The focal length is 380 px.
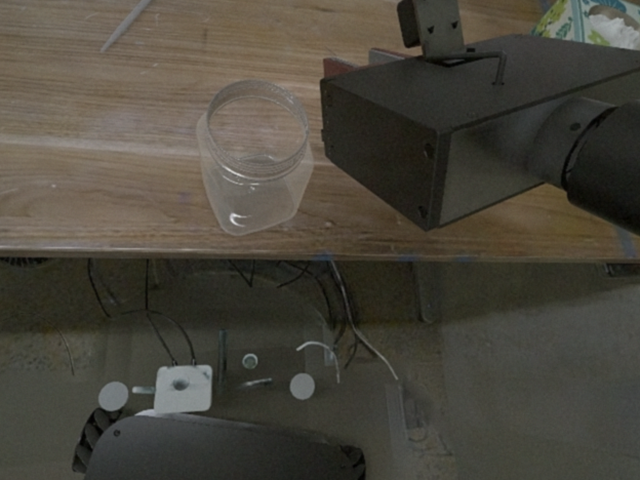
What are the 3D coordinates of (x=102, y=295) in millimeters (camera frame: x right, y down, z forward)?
(-653, 167, 1148)

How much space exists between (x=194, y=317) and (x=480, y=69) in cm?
114.8

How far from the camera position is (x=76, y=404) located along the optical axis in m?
1.045

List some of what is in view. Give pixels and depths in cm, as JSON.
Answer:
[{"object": "white tissue", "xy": [609, 32], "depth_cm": 41.9}, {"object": "clear container", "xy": [231, 135], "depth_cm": 38.4}]

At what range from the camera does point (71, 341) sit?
42.99 inches

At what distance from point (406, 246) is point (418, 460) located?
1.028 metres

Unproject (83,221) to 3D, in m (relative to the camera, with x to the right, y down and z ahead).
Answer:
(-0.228, -0.018, 0.370)

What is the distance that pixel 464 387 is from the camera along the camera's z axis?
118.8cm

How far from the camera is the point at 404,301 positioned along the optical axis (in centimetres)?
135.3

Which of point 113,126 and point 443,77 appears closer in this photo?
point 443,77

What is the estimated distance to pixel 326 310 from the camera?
1.282 meters

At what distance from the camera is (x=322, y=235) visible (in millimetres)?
419

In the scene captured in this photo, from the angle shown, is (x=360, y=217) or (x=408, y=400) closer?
(x=360, y=217)

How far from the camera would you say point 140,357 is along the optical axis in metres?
1.116

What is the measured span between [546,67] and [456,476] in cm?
134.1

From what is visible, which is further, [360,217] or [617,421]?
[617,421]

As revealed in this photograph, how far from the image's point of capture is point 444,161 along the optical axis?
0.140 m

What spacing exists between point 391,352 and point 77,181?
1.108 meters
